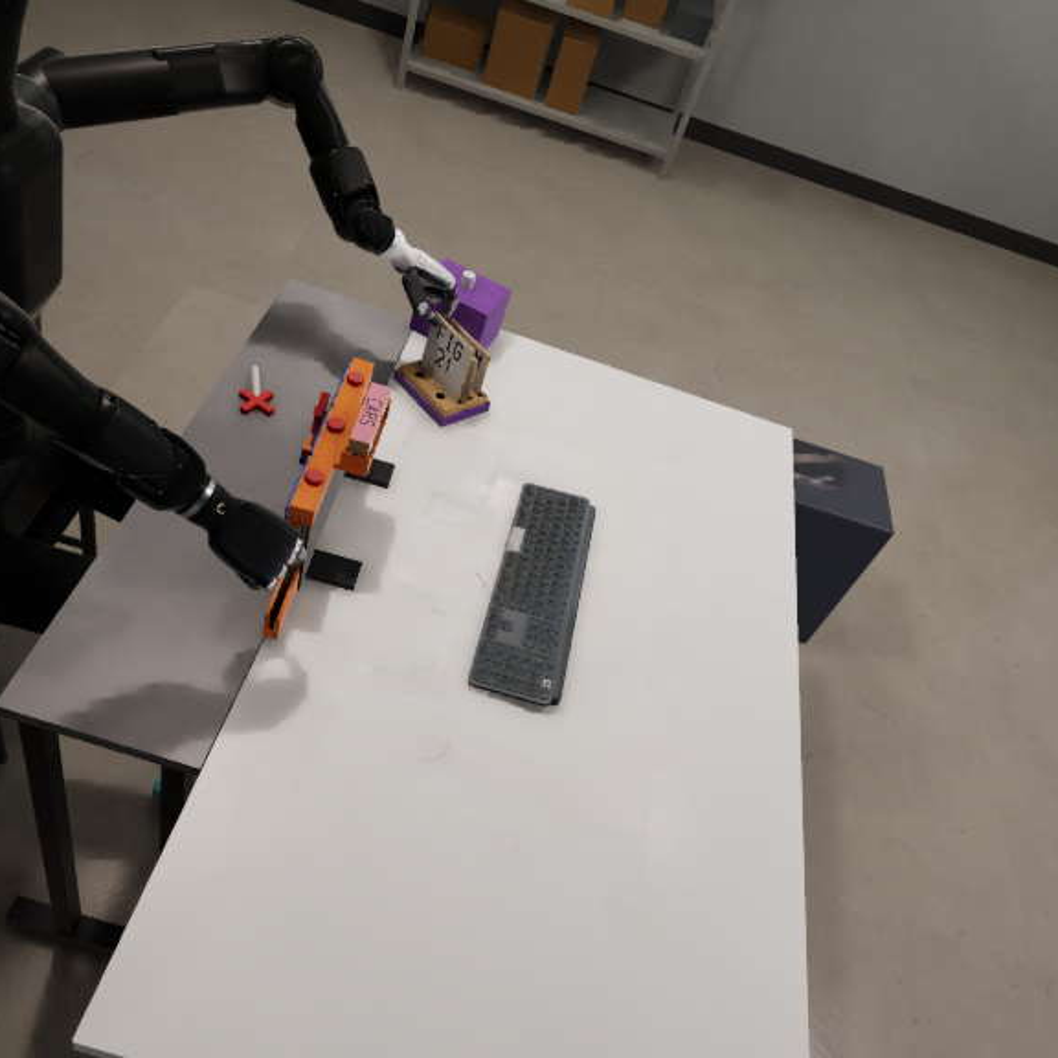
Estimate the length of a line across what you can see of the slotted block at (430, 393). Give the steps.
Physical span ≈ 15.7 cm
Opposite edges: (393, 375), (473, 415)
Span in pixels = √((473 - 393)² + (415 - 375)²) = 89 px
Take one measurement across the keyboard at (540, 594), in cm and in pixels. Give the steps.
Physical span ≈ 12.9 cm
Opposite edges: (494, 582), (578, 605)
Span in pixels = √((578 - 494)² + (605 - 582)²) = 87 px
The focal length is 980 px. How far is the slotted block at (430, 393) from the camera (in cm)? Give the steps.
Depth = focal length × physical span / span in pixels = 980 × 15.7 / 89 = 172.9 cm
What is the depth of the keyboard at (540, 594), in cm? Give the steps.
Depth = focal length × physical span / span in pixels = 980 × 12.9 / 87 = 145.3 cm
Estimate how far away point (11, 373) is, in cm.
89.1
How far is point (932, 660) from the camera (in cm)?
272.1
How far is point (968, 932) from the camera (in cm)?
216.8
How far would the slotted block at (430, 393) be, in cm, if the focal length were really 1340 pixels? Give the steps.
Depth = focal length × physical span / span in pixels = 1340 × 15.7 / 89 = 236.4 cm
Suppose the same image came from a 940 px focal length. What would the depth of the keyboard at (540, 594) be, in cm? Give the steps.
Depth = focal length × physical span / span in pixels = 940 × 12.9 / 87 = 139.4 cm
